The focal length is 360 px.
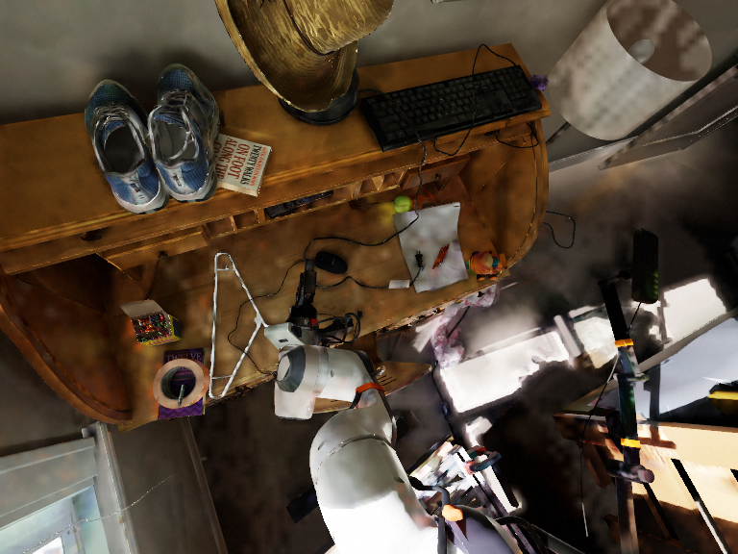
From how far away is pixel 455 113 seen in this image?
32.25 inches

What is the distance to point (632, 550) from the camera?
0.74 metres

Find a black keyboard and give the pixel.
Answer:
(449, 113)

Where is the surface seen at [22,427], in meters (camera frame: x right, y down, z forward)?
(-0.617, 0.268, 0.632)

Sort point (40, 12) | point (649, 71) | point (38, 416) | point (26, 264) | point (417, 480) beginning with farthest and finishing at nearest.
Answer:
point (649, 71) > point (38, 416) > point (26, 264) > point (40, 12) > point (417, 480)

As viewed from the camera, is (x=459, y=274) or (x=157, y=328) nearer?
(x=157, y=328)

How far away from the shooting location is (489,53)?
0.93 meters

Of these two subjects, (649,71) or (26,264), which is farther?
(649,71)

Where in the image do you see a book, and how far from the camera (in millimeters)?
(242,163), 682 millimeters

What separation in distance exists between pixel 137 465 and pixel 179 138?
89.5 cm

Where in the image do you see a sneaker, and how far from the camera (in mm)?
(130,176), 552 mm

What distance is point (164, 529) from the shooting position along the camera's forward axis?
1009 millimetres

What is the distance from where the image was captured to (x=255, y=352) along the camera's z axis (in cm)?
99.6

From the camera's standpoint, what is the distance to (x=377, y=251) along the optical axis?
1.17 m

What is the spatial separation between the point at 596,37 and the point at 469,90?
0.41 meters

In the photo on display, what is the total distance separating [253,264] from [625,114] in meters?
1.14

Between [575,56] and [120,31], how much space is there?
1.10 m

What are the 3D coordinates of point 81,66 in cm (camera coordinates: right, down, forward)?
(-51.3, -37.4, 63.3)

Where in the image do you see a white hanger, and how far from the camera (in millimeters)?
(258, 320), 1018 millimeters

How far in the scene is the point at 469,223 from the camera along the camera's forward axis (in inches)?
50.07

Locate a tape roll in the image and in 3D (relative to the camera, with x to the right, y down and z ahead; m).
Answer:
(204, 383), at (-0.404, 0.260, 0.870)

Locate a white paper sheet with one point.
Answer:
(437, 230)

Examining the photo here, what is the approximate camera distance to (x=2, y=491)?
533mm
